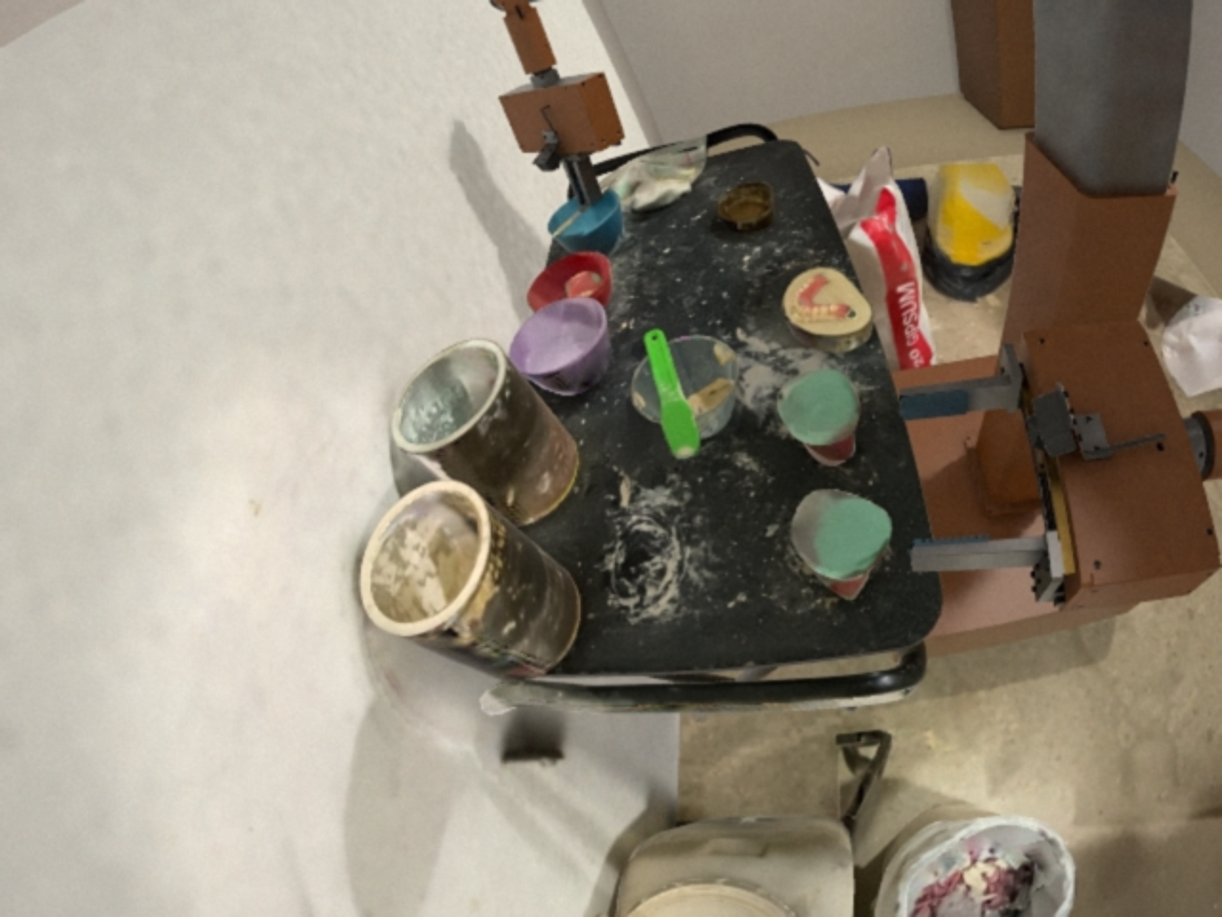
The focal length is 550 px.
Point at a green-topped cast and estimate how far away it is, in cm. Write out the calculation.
Location: (814, 407)
Edges: (803, 374), (846, 460)
Size in the image = sqrt((846 - 803)**2 + (460 - 374)**2) = 96 px
Actual size ~ 7.6 cm
Depth = focal length * actual size / size in the image = 550 * 7.6 / 96 = 43.5 cm
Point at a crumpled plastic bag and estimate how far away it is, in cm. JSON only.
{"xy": [667, 176], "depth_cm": 74.3}
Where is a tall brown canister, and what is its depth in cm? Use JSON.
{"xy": [459, 545], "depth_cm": 46.1}
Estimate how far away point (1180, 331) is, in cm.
84.6
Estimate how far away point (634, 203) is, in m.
0.74
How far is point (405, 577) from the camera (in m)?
0.42
